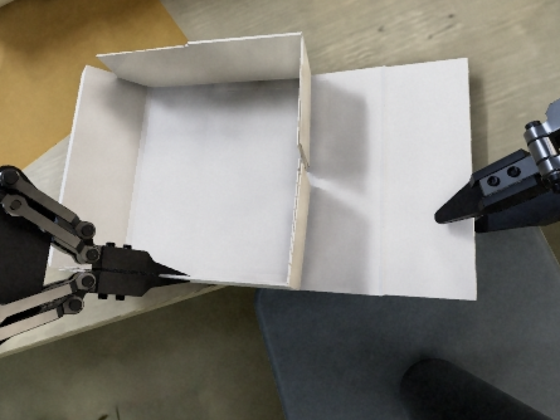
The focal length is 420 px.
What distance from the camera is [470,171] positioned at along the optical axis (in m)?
0.269

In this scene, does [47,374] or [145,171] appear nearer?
[145,171]

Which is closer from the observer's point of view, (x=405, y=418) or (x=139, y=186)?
(x=139, y=186)

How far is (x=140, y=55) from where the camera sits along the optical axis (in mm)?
291

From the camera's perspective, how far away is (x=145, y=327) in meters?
1.180

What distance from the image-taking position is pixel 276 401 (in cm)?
108.3

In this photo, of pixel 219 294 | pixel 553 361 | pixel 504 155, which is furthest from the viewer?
pixel 219 294

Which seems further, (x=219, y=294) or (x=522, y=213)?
(x=219, y=294)

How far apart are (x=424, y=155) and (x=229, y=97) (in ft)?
0.483

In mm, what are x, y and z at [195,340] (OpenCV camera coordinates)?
(-236, 359, 1150)

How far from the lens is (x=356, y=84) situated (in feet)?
0.995

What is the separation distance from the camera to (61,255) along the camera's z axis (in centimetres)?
28.0

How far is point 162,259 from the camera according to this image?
0.301m

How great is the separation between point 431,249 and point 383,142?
2.98 inches

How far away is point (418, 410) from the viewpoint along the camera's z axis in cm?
58.8

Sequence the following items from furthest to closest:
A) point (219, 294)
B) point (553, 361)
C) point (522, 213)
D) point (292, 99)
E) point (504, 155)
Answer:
point (219, 294), point (553, 361), point (292, 99), point (504, 155), point (522, 213)

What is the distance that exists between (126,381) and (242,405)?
0.340 metres

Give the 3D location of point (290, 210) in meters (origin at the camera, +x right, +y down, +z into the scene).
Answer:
(0.006, 0.000, 0.295)

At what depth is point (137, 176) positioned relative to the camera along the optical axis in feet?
1.041

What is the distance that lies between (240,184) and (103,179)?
10.3cm

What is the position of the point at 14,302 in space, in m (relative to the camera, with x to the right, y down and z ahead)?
(-0.125, 0.044, 0.188)

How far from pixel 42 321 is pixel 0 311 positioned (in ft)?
0.062

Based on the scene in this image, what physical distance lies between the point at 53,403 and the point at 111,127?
3.912ft
